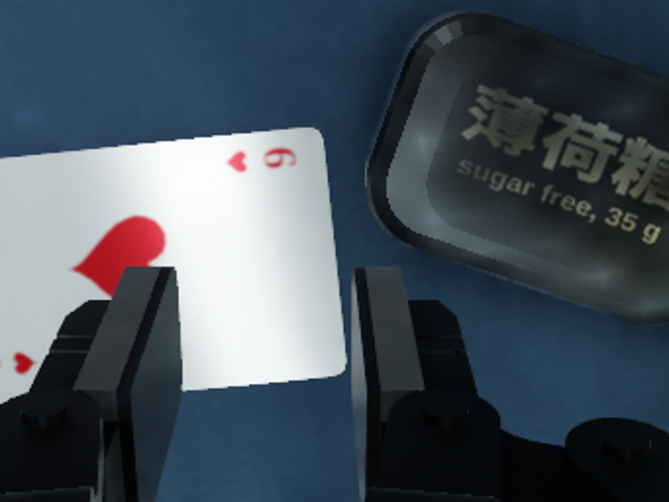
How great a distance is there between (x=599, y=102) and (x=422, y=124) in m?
0.034

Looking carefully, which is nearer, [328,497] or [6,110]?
[6,110]

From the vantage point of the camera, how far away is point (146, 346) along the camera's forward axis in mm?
146

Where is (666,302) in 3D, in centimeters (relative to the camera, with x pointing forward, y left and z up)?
(24.0, -6.6, -1.0)

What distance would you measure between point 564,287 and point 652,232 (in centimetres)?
2.0

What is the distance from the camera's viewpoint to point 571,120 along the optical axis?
23.1 centimetres

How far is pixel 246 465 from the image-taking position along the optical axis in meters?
0.276

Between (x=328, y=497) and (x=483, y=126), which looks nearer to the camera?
(x=483, y=126)

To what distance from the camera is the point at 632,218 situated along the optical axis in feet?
0.773

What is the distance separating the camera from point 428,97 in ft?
0.756

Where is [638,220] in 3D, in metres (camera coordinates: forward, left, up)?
(0.236, -0.060, 0.006)

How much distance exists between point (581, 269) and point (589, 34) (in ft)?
0.170

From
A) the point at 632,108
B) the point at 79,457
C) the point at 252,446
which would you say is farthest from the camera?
the point at 252,446

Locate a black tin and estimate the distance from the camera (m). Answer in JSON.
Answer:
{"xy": [562, 177], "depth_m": 0.234}

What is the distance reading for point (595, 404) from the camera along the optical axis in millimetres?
273

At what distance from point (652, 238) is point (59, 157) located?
4.91 inches

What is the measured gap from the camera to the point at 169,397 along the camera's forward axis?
16.5 cm

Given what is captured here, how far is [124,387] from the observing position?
0.447ft
